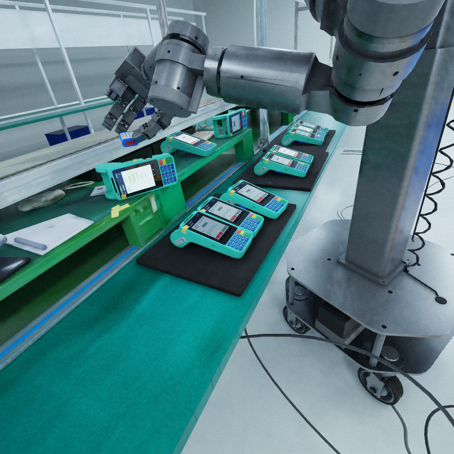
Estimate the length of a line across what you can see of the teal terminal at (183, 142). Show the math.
Physical span ≈ 16.9 cm
Edge pixels: (163, 141), (216, 145)
Span in pixels = √((216 - 163)² + (145 - 141)²) = 53 px
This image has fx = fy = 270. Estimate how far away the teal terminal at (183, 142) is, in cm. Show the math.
Depth = focal length × physical span / span in pixels = 270 × 16.9 / 53 = 86.1 cm
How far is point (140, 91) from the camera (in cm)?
58.7
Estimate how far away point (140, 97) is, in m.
0.642
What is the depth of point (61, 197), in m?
0.655
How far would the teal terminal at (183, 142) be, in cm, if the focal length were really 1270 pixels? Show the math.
Depth = focal length × physical span / span in pixels = 1270 × 16.9 / 53 = 405.0 cm
